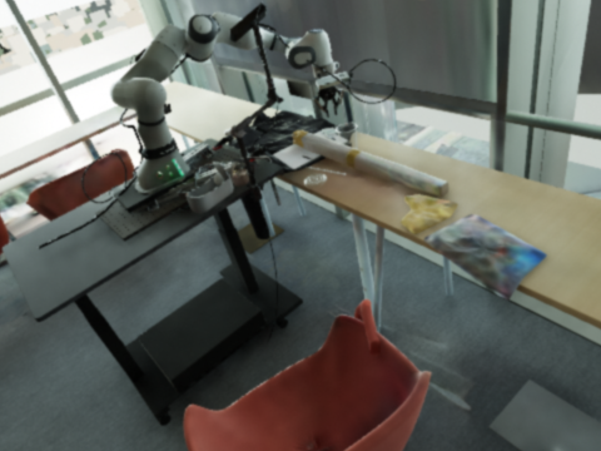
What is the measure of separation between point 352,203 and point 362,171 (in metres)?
0.221

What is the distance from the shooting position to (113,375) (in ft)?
7.139

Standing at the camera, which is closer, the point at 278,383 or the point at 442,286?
the point at 278,383

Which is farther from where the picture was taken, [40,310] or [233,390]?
[233,390]

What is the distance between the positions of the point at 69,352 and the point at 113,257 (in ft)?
3.845

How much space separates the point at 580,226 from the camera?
1.291 m

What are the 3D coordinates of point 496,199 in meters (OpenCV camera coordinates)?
(0.648, -0.085, 1.473)

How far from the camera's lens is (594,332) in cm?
176.5

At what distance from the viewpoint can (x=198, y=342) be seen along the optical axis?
1.952 metres

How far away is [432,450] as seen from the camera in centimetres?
156.0

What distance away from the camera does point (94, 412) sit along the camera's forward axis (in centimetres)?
202.2

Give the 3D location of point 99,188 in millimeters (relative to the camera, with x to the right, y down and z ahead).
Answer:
(-1240, -228, 2764)

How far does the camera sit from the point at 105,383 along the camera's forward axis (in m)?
2.142

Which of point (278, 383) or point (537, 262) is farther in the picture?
point (278, 383)

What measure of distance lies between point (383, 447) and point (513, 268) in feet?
1.961

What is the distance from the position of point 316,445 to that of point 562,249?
890 mm

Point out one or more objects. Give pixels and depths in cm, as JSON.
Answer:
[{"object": "yellow wrapper", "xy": [421, 221], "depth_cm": 145.4}, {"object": "clear plastic cup", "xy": [351, 134], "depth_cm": 187.3}, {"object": "multicoloured plastic bag", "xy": [487, 254], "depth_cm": 126.3}, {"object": "long tube", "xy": [327, 145], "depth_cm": 191.5}, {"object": "white board", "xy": [296, 157], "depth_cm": 200.6}]

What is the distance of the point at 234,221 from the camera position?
3033 mm
